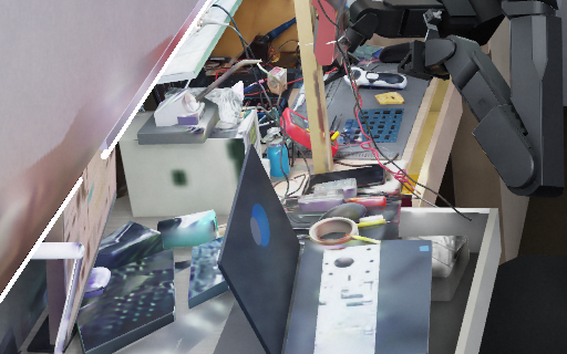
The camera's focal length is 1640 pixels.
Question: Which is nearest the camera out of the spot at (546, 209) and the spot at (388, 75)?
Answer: The spot at (388, 75) is the nearer one.

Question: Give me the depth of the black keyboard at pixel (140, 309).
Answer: Somewhere near 3.05 m.

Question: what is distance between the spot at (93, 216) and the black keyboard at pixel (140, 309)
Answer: I get 0.20 m.

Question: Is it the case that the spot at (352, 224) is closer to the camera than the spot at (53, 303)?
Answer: No.

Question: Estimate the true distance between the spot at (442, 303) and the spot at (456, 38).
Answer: Just about 0.52 m.

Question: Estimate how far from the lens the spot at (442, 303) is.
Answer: Roughly 3.17 m from the viewpoint.

